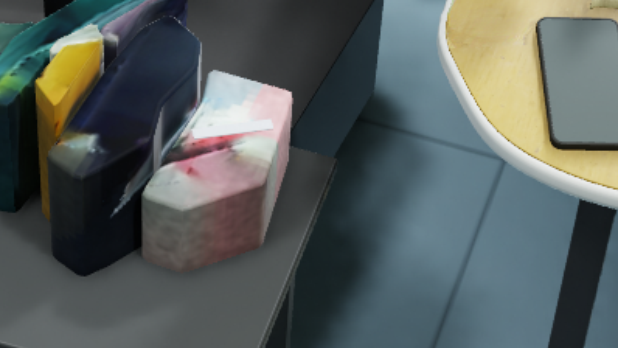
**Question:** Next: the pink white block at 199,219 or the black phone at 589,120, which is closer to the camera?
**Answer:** the black phone

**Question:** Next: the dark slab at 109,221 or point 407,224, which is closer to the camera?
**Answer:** the dark slab at 109,221

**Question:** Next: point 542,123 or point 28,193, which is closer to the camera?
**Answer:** point 542,123

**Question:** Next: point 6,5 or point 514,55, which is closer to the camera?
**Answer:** point 514,55

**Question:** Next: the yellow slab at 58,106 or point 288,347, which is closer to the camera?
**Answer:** the yellow slab at 58,106

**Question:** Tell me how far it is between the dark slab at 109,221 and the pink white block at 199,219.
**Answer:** 0.09 m

